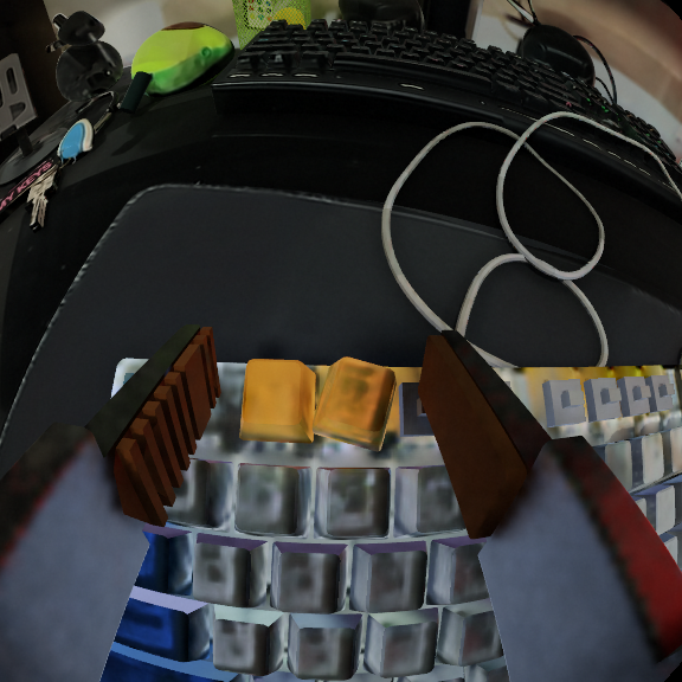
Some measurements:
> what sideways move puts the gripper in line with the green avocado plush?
0.125m left
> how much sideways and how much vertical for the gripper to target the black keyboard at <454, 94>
0.088m right; 0.109m up
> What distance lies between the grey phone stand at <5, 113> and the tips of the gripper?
approximately 0.333m
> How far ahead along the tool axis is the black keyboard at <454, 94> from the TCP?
approximately 0.170m
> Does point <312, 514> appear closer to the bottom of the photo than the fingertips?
yes
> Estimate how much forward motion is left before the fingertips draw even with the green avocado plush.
approximately 0.223m
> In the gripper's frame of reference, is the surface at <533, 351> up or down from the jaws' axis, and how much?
0.017m down
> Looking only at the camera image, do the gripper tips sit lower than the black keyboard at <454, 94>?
yes
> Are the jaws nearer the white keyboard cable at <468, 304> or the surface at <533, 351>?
the white keyboard cable at <468, 304>
